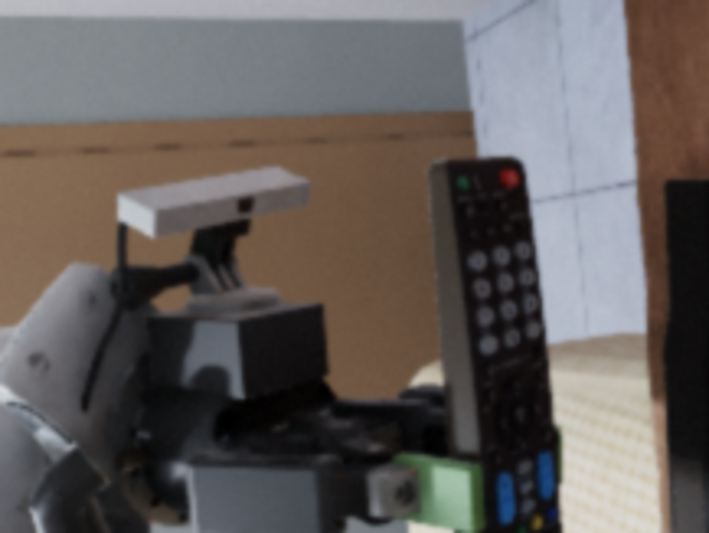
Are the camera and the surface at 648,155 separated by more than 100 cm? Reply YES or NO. NO
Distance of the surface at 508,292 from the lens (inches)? The camera is 14.1 in from the surface at 508,292.
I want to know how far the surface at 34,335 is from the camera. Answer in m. Roughly 0.436 m from the viewpoint.
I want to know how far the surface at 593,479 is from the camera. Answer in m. I'd estimate 0.829 m.
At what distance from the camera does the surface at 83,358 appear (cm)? I'd say 44.6 cm.
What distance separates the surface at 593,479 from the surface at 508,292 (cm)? Just about 52.1 cm.
